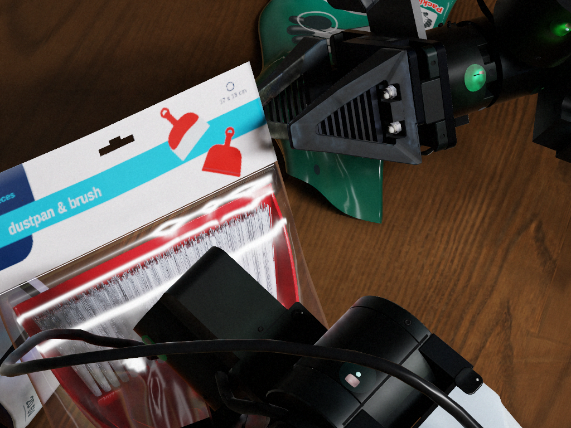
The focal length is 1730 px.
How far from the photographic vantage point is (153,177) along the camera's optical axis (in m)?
0.98

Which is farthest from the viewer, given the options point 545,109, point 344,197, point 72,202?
point 344,197

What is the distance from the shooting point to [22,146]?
137.6 cm

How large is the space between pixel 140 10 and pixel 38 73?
0.11 metres

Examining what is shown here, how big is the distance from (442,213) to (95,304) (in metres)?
0.48

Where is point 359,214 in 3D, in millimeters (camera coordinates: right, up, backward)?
(59, 0, -1376)

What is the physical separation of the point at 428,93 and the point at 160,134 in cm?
15.9

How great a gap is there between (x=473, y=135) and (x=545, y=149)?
0.201ft

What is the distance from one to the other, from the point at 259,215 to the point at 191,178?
0.161 ft

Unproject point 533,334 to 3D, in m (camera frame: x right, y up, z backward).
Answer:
(0.194, -0.094, -1.345)

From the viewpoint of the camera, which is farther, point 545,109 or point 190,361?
point 545,109

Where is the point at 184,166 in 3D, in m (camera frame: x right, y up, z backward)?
(-0.058, 0.027, -0.993)

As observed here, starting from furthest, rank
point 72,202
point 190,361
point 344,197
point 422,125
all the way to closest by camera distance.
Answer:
point 344,197 → point 422,125 → point 72,202 → point 190,361

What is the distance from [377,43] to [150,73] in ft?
1.42

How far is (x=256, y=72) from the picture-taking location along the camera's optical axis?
1435mm

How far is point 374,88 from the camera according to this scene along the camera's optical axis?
1003 millimetres

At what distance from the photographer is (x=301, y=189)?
4.545 feet

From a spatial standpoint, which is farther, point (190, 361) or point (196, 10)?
point (196, 10)

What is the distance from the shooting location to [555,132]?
3.561ft

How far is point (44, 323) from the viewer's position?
958mm

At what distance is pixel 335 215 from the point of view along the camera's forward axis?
1.38m

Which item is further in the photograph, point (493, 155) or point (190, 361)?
point (493, 155)

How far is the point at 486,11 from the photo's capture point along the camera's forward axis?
1.06m
